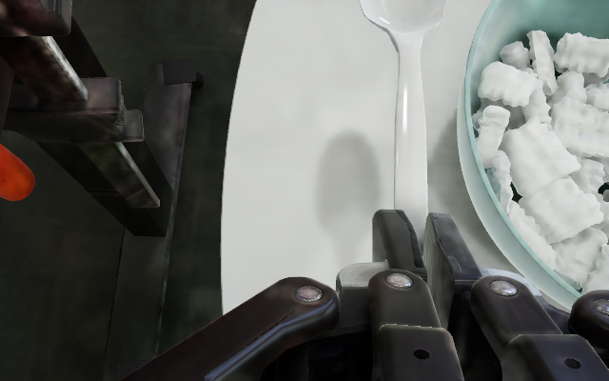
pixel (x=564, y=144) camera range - 267 mm.
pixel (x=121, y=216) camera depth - 842 mm.
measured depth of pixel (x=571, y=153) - 268 mm.
